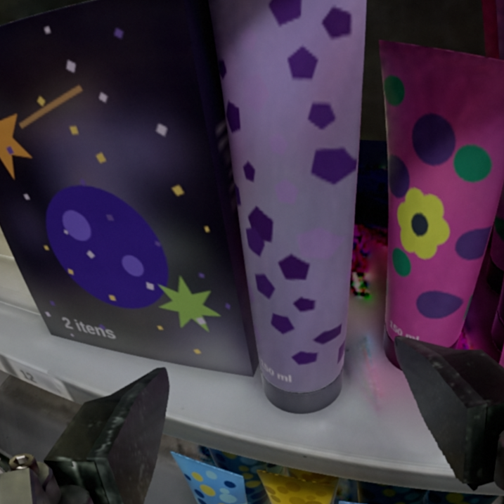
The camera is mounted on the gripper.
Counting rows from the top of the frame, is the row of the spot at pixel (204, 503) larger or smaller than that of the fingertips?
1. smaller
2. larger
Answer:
2
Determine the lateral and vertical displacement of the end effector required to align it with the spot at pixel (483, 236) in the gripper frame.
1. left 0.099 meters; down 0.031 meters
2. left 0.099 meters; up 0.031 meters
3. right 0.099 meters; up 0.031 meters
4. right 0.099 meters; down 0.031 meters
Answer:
3
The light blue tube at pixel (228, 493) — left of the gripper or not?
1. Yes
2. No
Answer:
1
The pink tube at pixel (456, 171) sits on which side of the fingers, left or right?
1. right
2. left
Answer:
1
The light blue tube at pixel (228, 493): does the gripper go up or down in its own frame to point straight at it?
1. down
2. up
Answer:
1
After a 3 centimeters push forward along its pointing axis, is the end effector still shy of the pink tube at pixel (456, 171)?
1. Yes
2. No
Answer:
1
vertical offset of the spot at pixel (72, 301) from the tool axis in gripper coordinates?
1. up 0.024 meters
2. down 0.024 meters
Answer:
2
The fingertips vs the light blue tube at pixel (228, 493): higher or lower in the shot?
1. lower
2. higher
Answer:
2
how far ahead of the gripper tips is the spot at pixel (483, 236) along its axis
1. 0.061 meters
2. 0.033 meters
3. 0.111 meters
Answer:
1
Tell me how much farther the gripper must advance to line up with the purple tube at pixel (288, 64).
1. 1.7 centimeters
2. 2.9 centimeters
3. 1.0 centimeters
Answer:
2
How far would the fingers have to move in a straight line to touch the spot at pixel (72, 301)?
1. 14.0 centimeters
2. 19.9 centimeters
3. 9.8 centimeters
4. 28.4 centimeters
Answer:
2
